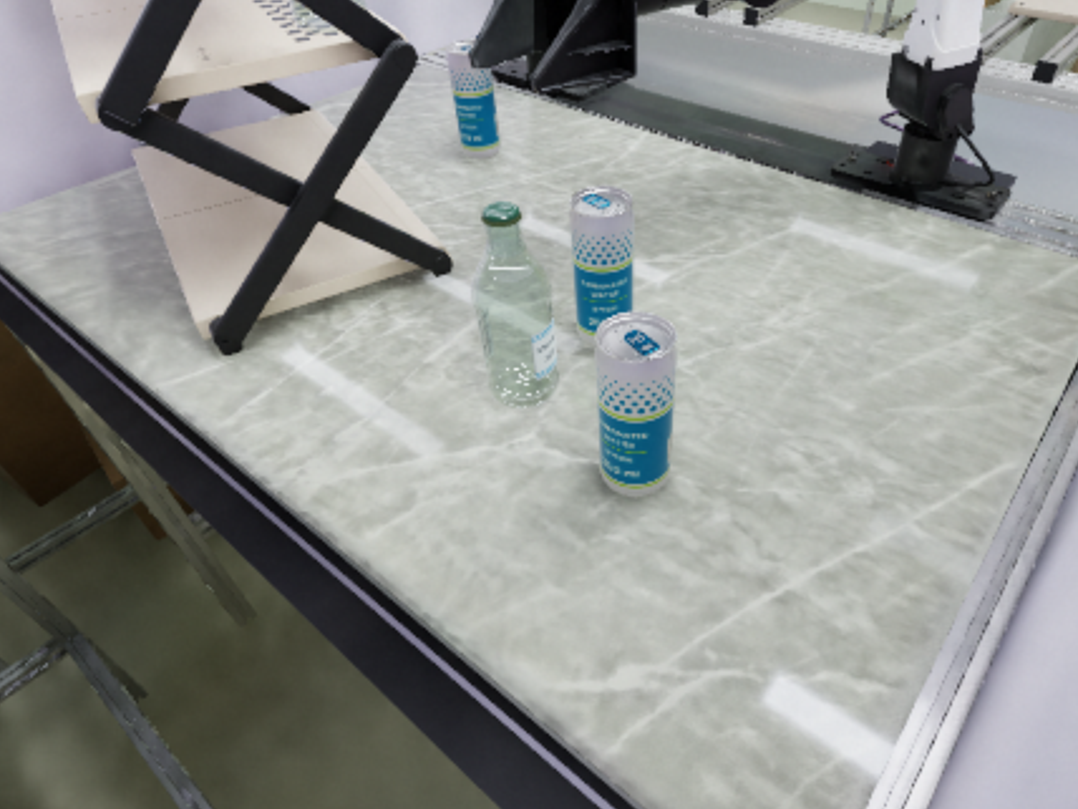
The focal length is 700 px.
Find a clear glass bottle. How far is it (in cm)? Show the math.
Location: (520, 381)
Opposite edges: (478, 331), (553, 324)
Size in pixels = sqrt((553 - 478)^2 + (331 - 324)^2) = 75 px
Real size: about 5.8 cm
Depth = focal length * real size / size in pixels = 700 * 5.8 / 75 = 54.1 cm
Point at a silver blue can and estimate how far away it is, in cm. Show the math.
Location: (646, 452)
Opposite edges: (635, 312), (635, 496)
Size in pixels = 496 - 312 = 184 px
Real size: about 13.5 cm
Depth = focal length * real size / size in pixels = 700 * 13.5 / 184 = 51.4 cm
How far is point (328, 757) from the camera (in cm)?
129.9
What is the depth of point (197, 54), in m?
0.562
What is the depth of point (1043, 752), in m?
0.252
